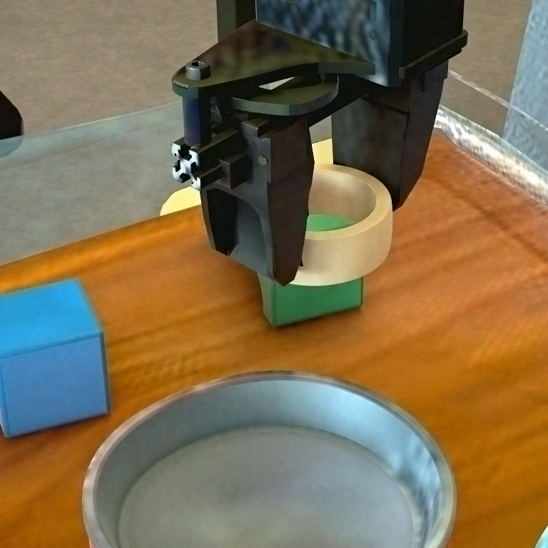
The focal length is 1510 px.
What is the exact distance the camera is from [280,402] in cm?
30.8

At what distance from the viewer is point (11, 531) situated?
0.386 metres

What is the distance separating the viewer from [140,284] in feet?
1.570

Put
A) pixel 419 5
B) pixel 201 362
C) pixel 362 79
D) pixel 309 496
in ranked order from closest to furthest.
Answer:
pixel 309 496 → pixel 419 5 → pixel 362 79 → pixel 201 362

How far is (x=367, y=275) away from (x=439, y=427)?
77 millimetres

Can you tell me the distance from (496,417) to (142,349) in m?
0.107

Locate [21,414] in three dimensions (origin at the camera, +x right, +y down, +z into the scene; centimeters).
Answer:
(-6.9, 3.8, 41.2)

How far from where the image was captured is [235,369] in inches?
17.36

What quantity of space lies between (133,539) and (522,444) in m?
0.160

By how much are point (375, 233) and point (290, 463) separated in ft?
0.372

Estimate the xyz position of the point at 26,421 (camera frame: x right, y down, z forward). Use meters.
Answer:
(-0.068, 0.041, 0.414)

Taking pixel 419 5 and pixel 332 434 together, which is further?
pixel 419 5

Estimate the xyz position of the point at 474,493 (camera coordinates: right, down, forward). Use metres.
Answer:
(0.053, 0.058, 0.395)

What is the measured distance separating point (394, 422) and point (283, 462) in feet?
0.077

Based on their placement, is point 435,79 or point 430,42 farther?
point 435,79

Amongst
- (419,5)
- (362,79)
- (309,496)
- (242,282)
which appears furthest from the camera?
(242,282)

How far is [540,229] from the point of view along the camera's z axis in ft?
1.646

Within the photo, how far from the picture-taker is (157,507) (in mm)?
289

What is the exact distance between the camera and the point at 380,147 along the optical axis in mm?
411

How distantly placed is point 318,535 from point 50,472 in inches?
5.52

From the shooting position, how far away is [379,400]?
300mm

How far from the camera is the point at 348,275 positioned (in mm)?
400

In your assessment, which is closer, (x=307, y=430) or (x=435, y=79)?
(x=307, y=430)
